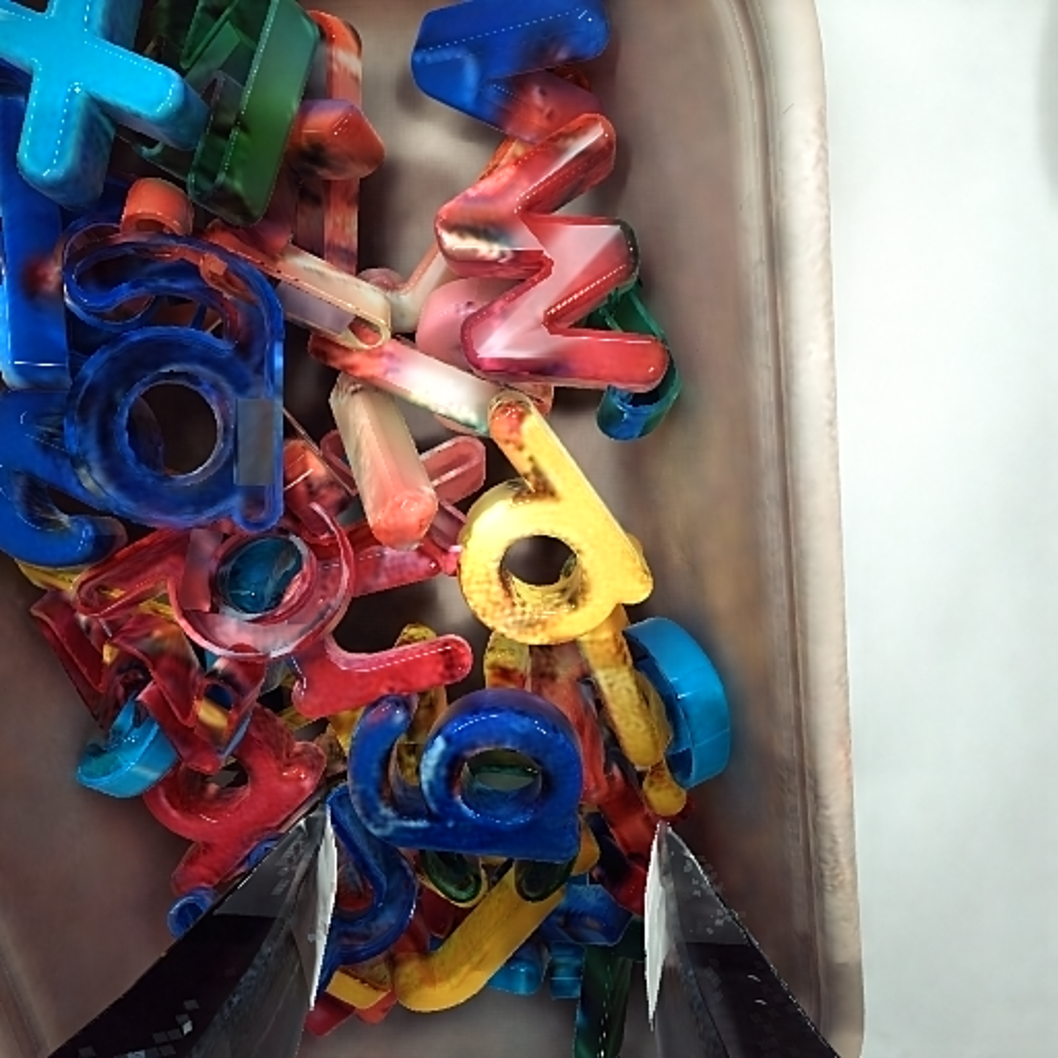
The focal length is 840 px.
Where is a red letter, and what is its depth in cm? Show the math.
Position in the image: (517, 333)
Opposite edges: (518, 157), (573, 386)
Apparent span = sqrt((573 - 518)**2 + (386 - 157)**2) = 236 px
Actual span ~ 2.8 cm
Depth = focal length * actual span / apparent span = 840 * 2.8 / 236 = 10.0 cm
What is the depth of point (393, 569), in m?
0.11
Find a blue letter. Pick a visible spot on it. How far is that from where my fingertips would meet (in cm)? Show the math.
Where the fingertips would meet: pixel (491, 855), depth ~ 10.5 cm
Blue letter: pixel (517, 821), depth ~ 11.4 cm
Ahead = object depth - fingertip depth = 11.4 - 10.5 = 0.9 cm
Right of the fingertips ~ 0.3 cm
Down from the fingertips ~ -0.1 cm
Straight-line distance = sqrt(ahead**2 + right**2 + down**2) = sqrt(0.9**2 + 0.3**2 + (-0.1)**2) = 1.0 cm
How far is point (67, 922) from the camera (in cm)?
11.4
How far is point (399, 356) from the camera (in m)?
0.11
